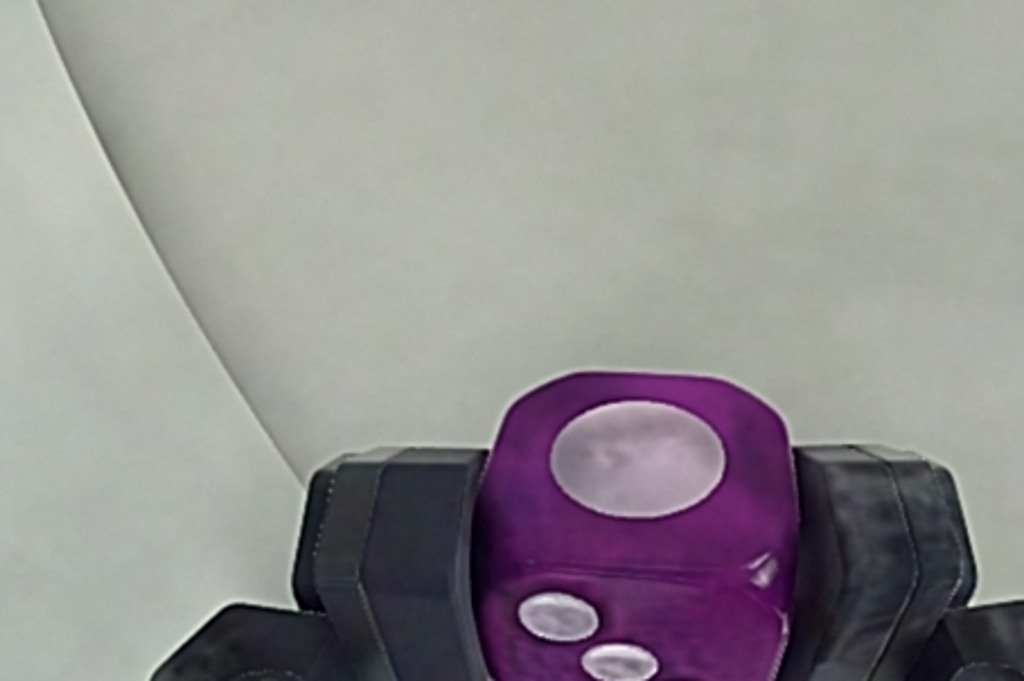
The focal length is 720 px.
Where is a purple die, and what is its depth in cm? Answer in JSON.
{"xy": [612, 628], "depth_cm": 7.7}
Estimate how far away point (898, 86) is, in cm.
12.6
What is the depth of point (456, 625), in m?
0.072
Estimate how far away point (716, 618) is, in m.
0.074
